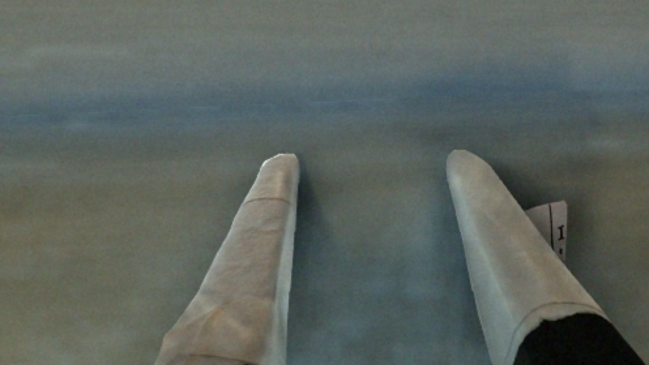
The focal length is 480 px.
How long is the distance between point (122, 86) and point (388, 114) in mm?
114

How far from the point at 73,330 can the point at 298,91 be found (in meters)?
0.118

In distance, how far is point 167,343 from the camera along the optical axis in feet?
0.248

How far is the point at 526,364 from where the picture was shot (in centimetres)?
7.1

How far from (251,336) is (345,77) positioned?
0.454 feet

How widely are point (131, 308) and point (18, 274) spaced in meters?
0.029

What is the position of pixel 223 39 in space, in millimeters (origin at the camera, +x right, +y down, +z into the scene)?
(-39, -56, 191)

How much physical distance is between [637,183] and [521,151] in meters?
0.029

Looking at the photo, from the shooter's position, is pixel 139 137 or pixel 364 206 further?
pixel 139 137

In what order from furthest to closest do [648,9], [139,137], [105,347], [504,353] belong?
[648,9] → [139,137] → [105,347] → [504,353]

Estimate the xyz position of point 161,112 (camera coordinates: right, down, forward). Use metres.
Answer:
(-0.052, -0.023, 0.159)

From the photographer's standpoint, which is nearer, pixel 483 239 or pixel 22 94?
pixel 483 239

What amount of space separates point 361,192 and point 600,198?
6.0 centimetres

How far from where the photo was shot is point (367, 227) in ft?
0.389

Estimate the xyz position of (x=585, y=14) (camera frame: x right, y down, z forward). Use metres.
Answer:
(0.104, -0.067, 0.185)

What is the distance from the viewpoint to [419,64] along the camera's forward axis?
19.2 cm

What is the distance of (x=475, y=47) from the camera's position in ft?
0.620

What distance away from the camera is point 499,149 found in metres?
0.128

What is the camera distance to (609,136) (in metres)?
0.128

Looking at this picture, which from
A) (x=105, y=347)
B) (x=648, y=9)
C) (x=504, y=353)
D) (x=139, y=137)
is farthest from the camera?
(x=648, y=9)

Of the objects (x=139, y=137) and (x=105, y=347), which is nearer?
(x=105, y=347)

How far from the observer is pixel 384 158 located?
0.423ft

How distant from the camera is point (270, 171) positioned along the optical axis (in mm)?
119
